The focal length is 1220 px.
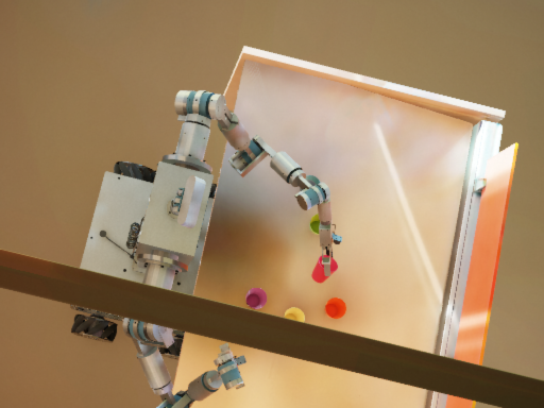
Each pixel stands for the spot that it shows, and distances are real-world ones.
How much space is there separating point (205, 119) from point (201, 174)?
0.206 metres

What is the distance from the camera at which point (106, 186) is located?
192.07 inches

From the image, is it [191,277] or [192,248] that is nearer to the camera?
[192,248]

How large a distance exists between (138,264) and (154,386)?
2.932 feet

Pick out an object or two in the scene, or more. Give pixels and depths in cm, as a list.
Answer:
- pink plastic cup (318, 271): 437.8 cm
- red plastic cup (335, 304): 450.2 cm
- purple plastic cup (254, 302): 446.2 cm

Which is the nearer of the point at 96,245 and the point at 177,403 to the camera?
the point at 177,403

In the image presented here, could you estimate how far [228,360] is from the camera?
3830 mm

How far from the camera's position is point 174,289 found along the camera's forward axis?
4.845 meters

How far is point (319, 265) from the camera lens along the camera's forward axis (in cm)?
436.4

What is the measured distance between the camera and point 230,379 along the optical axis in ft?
12.484

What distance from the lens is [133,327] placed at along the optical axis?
3845 mm

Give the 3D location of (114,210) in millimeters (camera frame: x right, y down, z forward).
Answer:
(-628, 27, 4865)

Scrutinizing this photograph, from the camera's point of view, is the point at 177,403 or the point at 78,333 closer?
the point at 177,403

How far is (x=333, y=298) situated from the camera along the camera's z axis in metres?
4.425

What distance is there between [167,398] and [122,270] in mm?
938

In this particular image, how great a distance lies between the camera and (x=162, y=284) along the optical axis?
3.861 metres

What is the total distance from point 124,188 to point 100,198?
4.11 inches

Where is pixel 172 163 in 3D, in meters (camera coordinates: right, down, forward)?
(-0.323, -0.133, 3.971)
